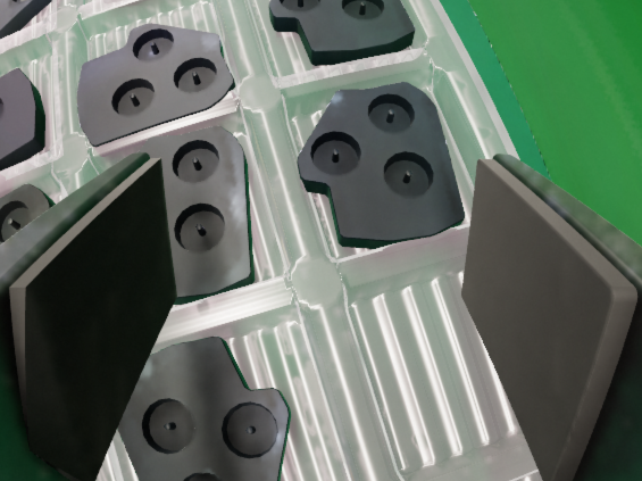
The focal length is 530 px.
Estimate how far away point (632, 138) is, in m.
0.156
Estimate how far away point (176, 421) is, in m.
0.125
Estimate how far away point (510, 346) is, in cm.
7.5
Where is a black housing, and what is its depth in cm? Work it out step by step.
Pixel: (372, 197)
Edge pixels: (303, 183), (447, 147)
Size in the image = √((447 - 303)² + (183 - 147)²) = 148 px
Physical size ≈ 4.0 cm
Distance = focal length × physical size / size in the image = 530 × 4.0 / 148 = 14.3 cm
